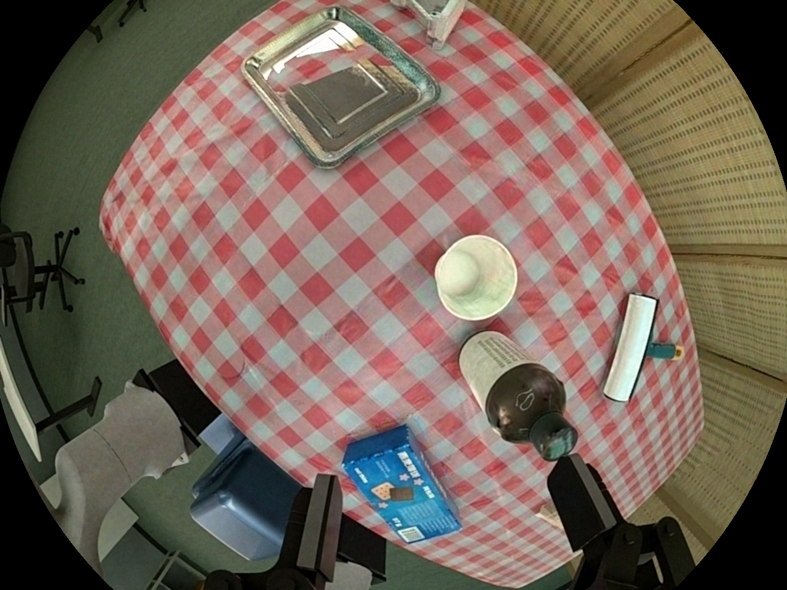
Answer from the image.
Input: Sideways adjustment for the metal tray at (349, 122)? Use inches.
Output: left by 3 inches
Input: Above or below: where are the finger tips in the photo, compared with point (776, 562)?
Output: above
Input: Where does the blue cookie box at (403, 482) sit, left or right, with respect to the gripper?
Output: left
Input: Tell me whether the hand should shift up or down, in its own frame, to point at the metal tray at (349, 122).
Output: up
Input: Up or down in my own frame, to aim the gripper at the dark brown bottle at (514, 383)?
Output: down
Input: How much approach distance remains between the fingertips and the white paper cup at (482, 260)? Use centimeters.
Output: ~23 centimeters
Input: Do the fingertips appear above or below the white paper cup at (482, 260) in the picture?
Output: below
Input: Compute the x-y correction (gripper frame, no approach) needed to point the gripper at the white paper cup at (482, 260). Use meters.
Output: right by 0.07 meters, then up by 0.03 meters
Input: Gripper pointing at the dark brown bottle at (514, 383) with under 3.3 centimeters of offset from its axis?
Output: no
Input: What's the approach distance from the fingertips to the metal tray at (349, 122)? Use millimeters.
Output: ~283 millimeters
